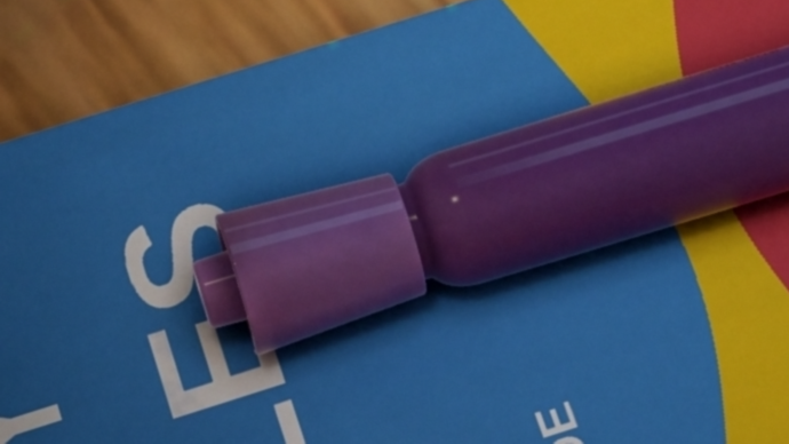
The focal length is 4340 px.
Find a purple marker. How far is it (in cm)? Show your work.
Location: (644, 185)
Edge pixels: (739, 60), (780, 193)
Size in the image = √((780 - 739)² + (193 - 60)²) = 139 px
Physical size ≈ 1.8 cm
Distance = focal length · physical size / size in the image = 4340 · 1.8 / 139 = 56.2 cm
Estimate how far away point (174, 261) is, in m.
0.559
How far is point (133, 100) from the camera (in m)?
0.618
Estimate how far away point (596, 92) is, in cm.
57.1
